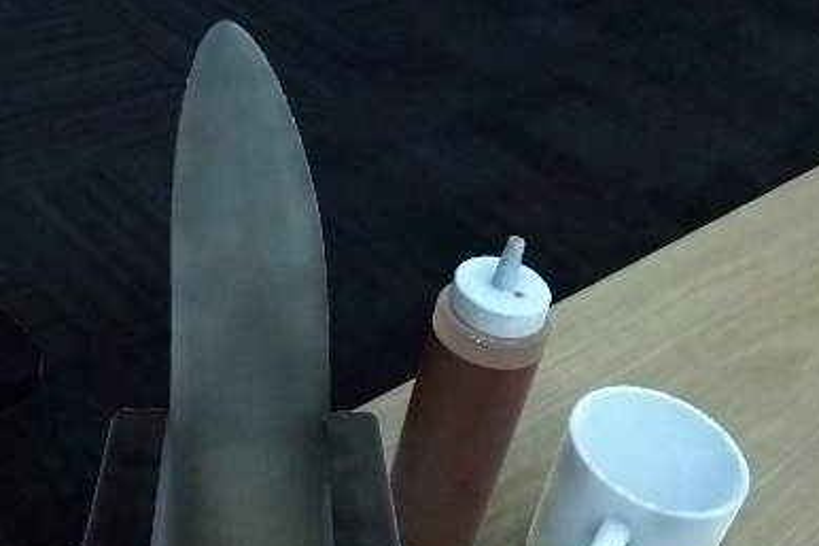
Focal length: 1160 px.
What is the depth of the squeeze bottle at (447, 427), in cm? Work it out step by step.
Physical size ≈ 4.7 cm
Edge pixels: (405, 413), (510, 448)
Size in pixels = √((510 − 405)² + (448 − 413)²) = 111 px
Depth = focal length × physical size ÷ size in pixels = 1160 × 4.7 ÷ 111 = 49.1 cm
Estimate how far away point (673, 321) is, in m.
0.739
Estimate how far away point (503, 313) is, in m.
0.463
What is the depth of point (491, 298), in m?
0.470
